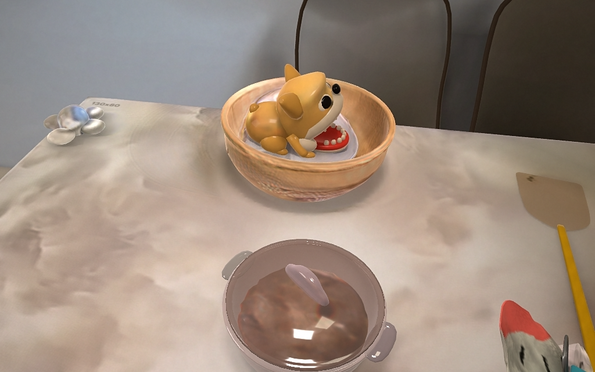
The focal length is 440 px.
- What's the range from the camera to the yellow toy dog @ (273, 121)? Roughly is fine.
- Around 0.64 meters
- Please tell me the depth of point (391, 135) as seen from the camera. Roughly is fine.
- Around 0.61 meters
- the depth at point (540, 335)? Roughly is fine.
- Around 0.31 meters
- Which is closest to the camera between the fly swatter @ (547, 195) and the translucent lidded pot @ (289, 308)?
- The translucent lidded pot
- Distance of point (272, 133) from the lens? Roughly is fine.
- Around 0.64 meters
